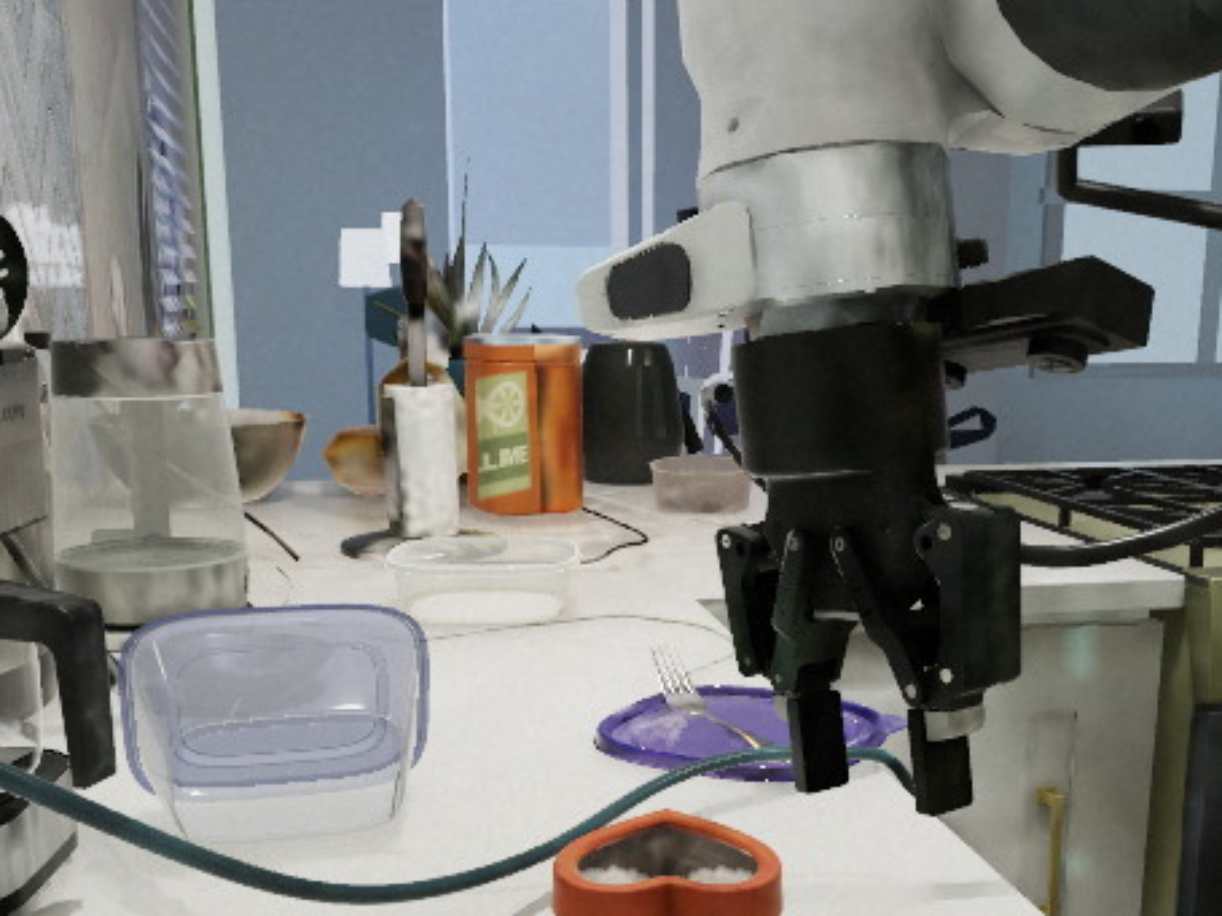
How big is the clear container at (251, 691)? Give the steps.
Actual size ≈ 14.8 cm
Opposite edges: (132, 726), (421, 726)
Apparent size = 421 − 132 = 289 px
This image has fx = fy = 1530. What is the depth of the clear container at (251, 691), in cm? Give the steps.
Depth = focal length × actual size / apparent size = 1530 × 14.8 / 289 = 78.4 cm
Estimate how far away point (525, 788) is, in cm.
87.7
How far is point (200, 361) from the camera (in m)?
1.184
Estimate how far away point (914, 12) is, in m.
0.497
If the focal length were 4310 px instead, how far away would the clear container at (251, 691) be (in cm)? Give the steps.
Depth = focal length × actual size / apparent size = 4310 × 14.8 / 289 = 220.7 cm
